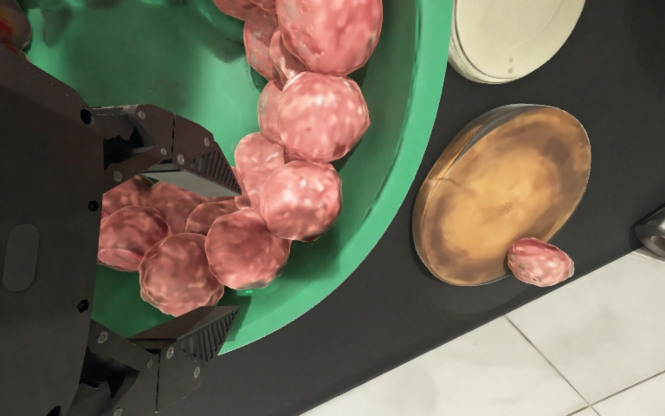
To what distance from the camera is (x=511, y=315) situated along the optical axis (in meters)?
0.493

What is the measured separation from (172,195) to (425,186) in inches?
11.56

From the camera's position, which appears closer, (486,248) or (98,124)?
(98,124)

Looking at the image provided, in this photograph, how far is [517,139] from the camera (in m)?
0.316

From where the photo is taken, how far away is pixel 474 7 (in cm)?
25.4

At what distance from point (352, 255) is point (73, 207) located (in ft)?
0.538

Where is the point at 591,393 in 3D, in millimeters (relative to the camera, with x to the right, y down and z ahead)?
(354, 254, 365)

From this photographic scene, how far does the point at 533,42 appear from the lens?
0.276 m

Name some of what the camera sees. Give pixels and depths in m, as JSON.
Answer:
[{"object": "round brown wooden board", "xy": [464, 232], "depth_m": 0.360}, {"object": "meatball", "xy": [253, 244], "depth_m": 0.206}]

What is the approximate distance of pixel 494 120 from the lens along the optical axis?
0.303m

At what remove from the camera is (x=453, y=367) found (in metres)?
0.468

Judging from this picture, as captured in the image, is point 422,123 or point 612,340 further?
point 612,340

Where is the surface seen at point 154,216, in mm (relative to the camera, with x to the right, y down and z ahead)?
(-170, 8, 255)

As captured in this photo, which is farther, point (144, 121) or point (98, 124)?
point (144, 121)

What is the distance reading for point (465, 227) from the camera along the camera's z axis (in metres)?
0.357

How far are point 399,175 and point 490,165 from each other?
20.9cm

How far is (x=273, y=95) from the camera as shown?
0.236 meters

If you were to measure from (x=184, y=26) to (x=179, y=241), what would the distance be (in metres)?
0.202
